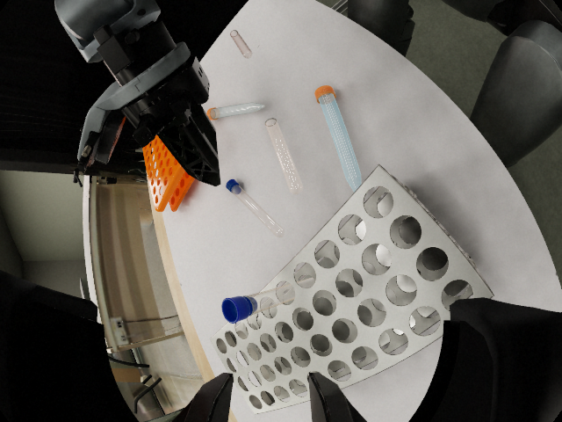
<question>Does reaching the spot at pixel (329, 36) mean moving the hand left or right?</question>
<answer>Right</answer>
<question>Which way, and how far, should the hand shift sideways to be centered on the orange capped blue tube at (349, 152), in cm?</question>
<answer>Right 6.5 cm</answer>
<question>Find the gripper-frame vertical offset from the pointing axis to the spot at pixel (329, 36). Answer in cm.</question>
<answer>Up 28.0 cm</answer>
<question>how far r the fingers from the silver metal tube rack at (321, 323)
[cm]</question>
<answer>6.4 cm</answer>
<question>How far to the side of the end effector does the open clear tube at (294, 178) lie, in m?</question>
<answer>Right 0.018 m</answer>
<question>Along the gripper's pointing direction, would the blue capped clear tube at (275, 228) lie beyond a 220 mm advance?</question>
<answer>No</answer>
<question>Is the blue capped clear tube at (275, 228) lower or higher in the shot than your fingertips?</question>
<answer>Higher</answer>
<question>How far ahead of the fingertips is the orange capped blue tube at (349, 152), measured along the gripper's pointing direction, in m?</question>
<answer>0.119 m</answer>
